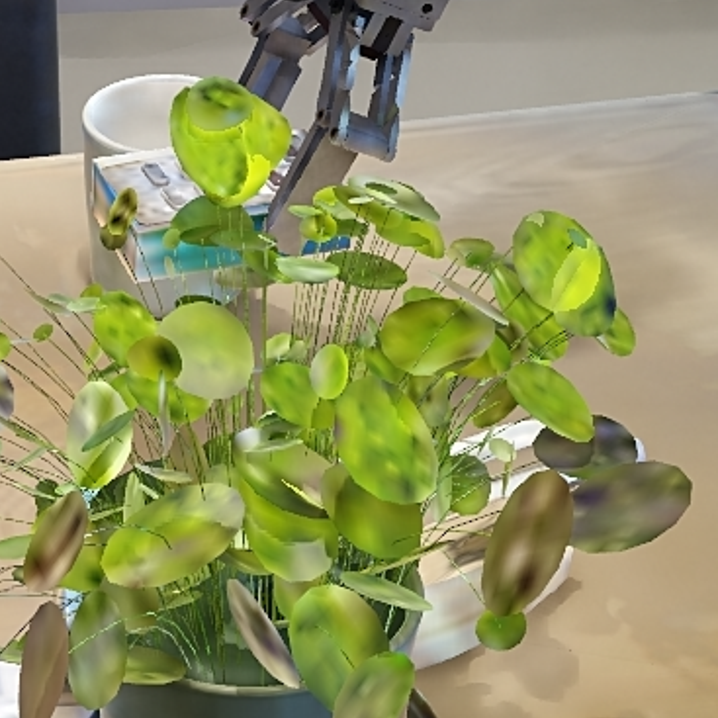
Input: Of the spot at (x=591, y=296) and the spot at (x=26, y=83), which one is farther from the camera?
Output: The spot at (x=26, y=83).
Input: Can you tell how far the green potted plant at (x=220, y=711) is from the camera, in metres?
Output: Around 1.66 m.
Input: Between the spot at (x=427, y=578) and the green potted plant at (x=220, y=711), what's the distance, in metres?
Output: Around 0.23 m.
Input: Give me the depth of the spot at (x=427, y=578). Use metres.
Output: Around 1.86 m.
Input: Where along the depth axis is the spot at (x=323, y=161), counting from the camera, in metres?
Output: Around 1.87 m.
